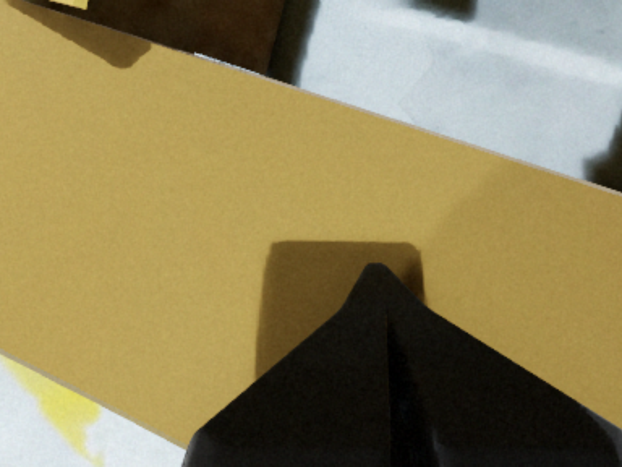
The z-distance from the camera to the spot at (x=243, y=200) is 16.0 centimetres.
The distance from the camera to the spot at (x=360, y=289) is 9.8 centimetres.
The photo places the spot at (x=601, y=321) at a depth of 13.4 centimetres.
The Euclidean distance from the spot at (x=601, y=321) to the spot at (x=486, y=279) measures 3.1 centimetres.
A straight line from the spot at (x=80, y=425) to the spot at (x=253, y=286) would be 69.4 centimetres long.
Comparing the spot at (x=80, y=425) with the spot at (x=253, y=286), the object at greater depth is the spot at (x=80, y=425).
Going straight from the spot at (x=485, y=114) to the spot at (x=243, y=200) covers 38.7 centimetres.
In the depth comparison of the spot at (x=486, y=279) and the spot at (x=485, y=114), the closer one is the spot at (x=486, y=279).
